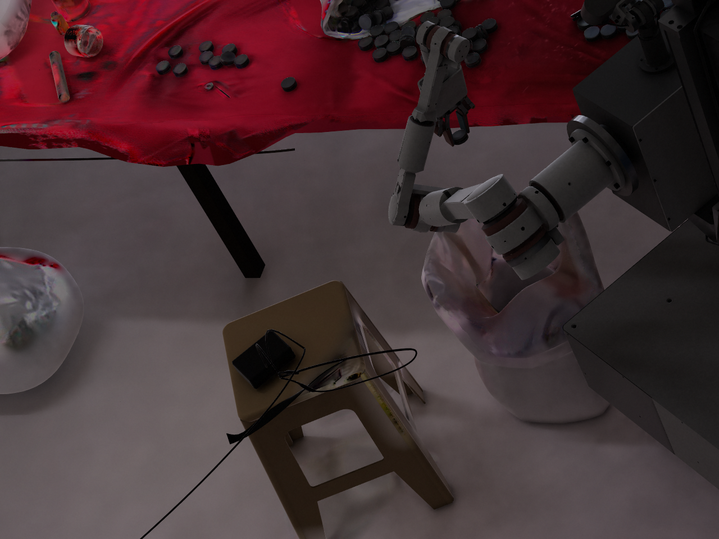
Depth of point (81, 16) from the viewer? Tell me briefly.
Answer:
Roughly 4.54 meters from the viewpoint.
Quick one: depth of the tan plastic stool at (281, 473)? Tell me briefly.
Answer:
Estimated at 4.01 meters.
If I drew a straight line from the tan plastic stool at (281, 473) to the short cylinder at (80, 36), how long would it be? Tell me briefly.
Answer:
Approximately 1.14 meters.
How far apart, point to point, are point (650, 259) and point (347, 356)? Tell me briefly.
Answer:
About 0.65 meters, straight-line.
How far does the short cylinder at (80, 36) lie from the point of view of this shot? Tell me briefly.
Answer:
Estimated at 4.38 meters.
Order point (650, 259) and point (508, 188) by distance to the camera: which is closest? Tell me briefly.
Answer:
Point (508, 188), I think.
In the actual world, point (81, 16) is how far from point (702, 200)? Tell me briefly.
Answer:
Close to 1.78 meters.
